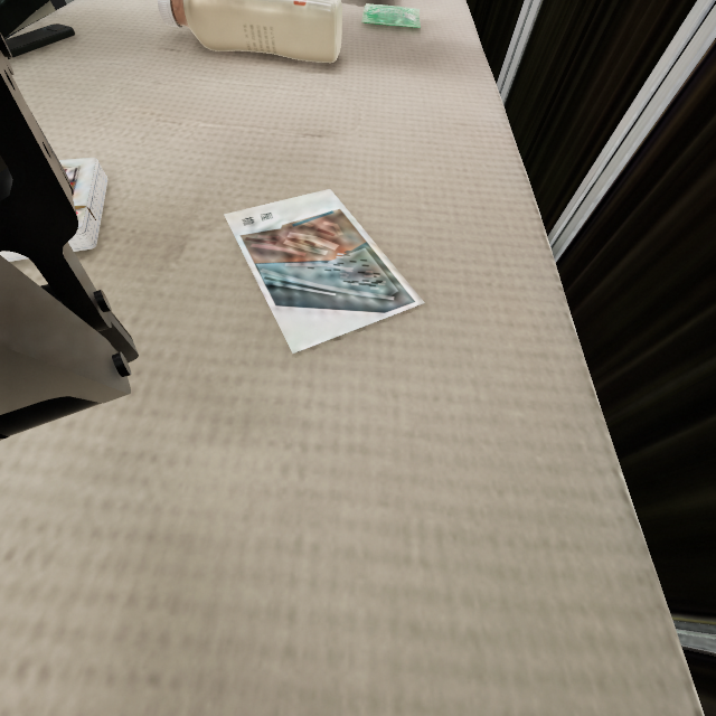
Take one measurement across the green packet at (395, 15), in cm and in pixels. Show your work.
Real span: about 9.0 cm
Endpoints: (362, 13), (419, 18)
Span in the image = sqrt((419 - 362)^2 + (18 - 13)^2) = 57 px
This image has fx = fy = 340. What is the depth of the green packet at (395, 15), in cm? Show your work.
Depth = focal length * real span / span in the image = 340 * 9.0 / 57 = 53.7 cm
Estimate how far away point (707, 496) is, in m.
0.499
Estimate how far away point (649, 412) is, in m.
0.549
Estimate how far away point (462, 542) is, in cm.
15.3
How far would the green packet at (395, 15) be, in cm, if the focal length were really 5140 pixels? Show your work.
Depth = focal length * real span / span in the image = 5140 * 9.0 / 57 = 811.6 cm
